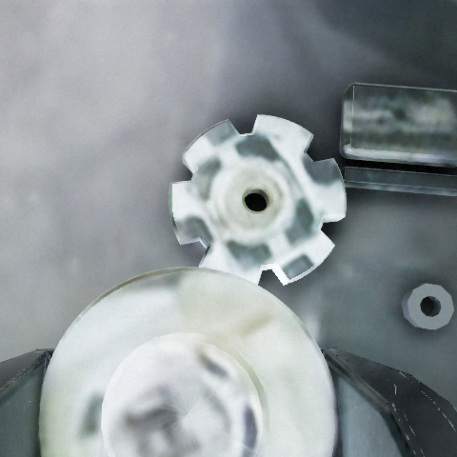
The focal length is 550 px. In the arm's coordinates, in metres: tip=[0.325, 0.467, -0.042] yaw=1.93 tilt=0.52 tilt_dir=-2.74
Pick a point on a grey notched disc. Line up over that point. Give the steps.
Grey notched disc: at (296, 201)
Where the gripper would land: (191, 339)
Error right in the picture: about 0.025 m
Error up in the picture: about 0.032 m
Picture right, in the arm's axes = (cos(yaw), sin(yaw)) = (cos(1.93), sin(1.93)) = (-0.352, 0.936)
Picture up, in the arm's axes = (-sin(yaw), cos(yaw)) = (-0.936, -0.352)
Move = error right * picture right + error up * picture up = 0.025 * (-0.352, 0.936) + 0.032 * (-0.936, -0.352) = (-0.039, 0.012) m
New position = tip + move = (0.325, 0.467) + (-0.039, 0.012) = (0.286, 0.479) m
Distance to move = sqrt((-0.039)^2 + 0.012^2) = 0.041 m
Lined up already (within 0.02 m)? 0.041 >= 0.02, so no
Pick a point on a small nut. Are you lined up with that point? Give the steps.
Small nut: at (439, 303)
Where the gripper would land: (191, 339)
Error right in the picture: about 0.058 m
Error up in the picture: about 0.009 m
Picture right, in the arm's axes = (cos(yaw), sin(yaw)) = (cos(1.93), sin(1.93)) = (-0.352, 0.936)
Picture up, in the arm's axes = (-sin(yaw), cos(yaw)) = (-0.936, -0.352)
Move = error right * picture right + error up * picture up = 0.058 * (-0.352, 0.936) + 0.009 * (-0.936, -0.352) = (-0.029, 0.051) m
New position = tip + move = (0.325, 0.467) + (-0.029, 0.051) = (0.296, 0.518) m
Distance to move = sqrt((-0.029)^2 + 0.051^2) = 0.059 m
Lined up (within 0.02 m)? 0.059 >= 0.02, so no
